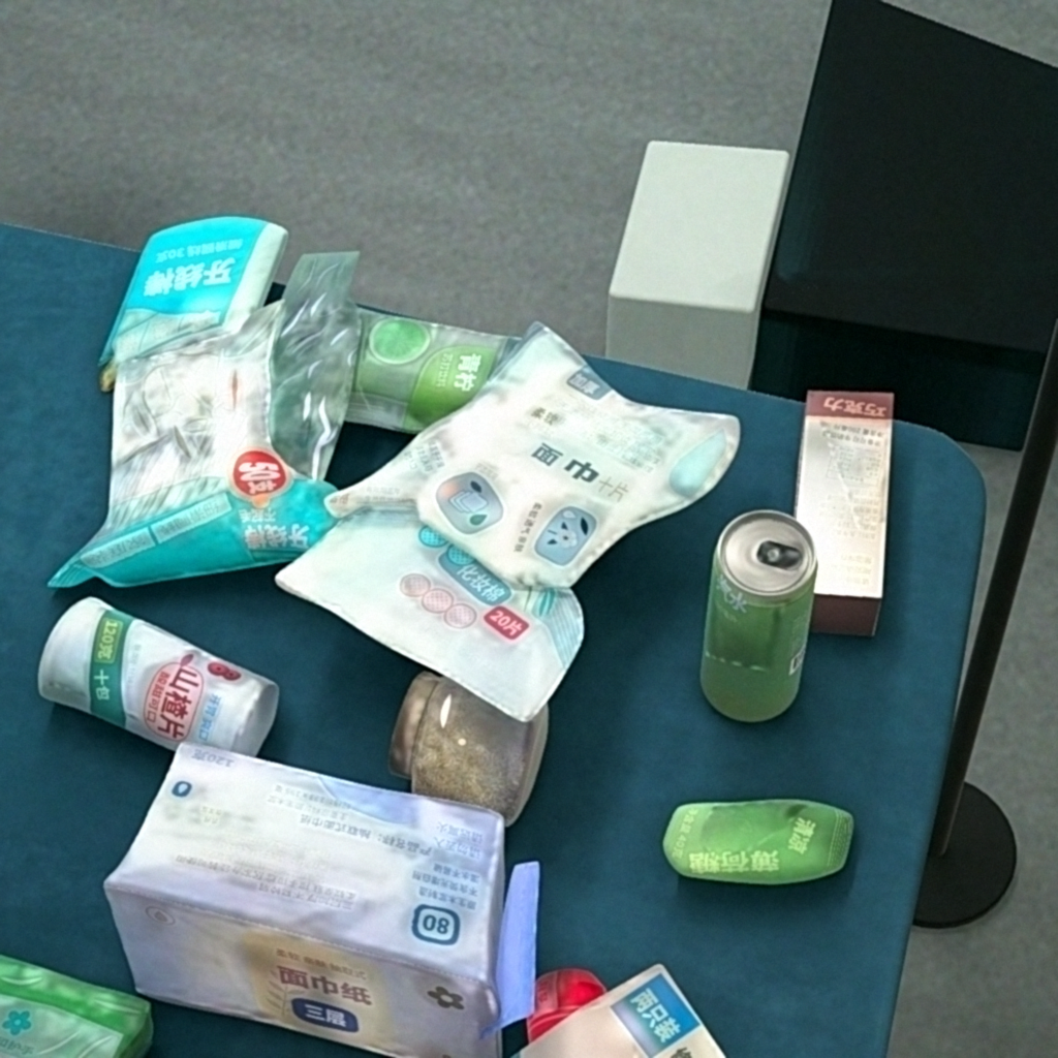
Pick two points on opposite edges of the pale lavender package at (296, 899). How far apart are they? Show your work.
Actual size ≈ 21.9 cm
Edges: (122, 861), (535, 953)
Size in the image = √((535 − 122)² + (953 − 861)²) = 423 px
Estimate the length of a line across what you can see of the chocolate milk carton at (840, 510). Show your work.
Actual size ≈ 14.7 cm
Edges: (833, 633), (847, 392)
Size in the image = √((847 − 833)² + (633 − 392)²) = 241 px
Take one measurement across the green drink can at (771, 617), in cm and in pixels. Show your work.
Actual size ≈ 5.6 cm
Edges: (707, 608), (808, 623)
Size in the image = √((808 − 707)² + (623 − 608)²) = 102 px
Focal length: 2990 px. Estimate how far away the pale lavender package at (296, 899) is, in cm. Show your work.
Depth = focal length × actual size / size in the image = 2990 × 21.9 / 423 = 154.8 cm
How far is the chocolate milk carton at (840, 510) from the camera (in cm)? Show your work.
Depth = focal length × actual size / size in the image = 2990 × 14.7 / 241 = 182.4 cm
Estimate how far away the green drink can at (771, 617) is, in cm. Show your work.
Depth = focal length × actual size / size in the image = 2990 × 5.6 / 102 = 164.2 cm
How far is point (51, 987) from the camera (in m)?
1.589
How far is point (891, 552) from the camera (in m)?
1.778
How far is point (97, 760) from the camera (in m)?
1.702
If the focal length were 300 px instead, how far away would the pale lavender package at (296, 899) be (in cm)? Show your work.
Depth = focal length × actual size / size in the image = 300 × 21.9 / 423 = 15.5 cm
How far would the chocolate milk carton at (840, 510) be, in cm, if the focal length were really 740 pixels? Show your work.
Depth = focal length × actual size / size in the image = 740 × 14.7 / 241 = 45.1 cm
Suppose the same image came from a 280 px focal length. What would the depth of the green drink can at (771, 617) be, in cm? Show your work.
Depth = focal length × actual size / size in the image = 280 × 5.6 / 102 = 15.4 cm
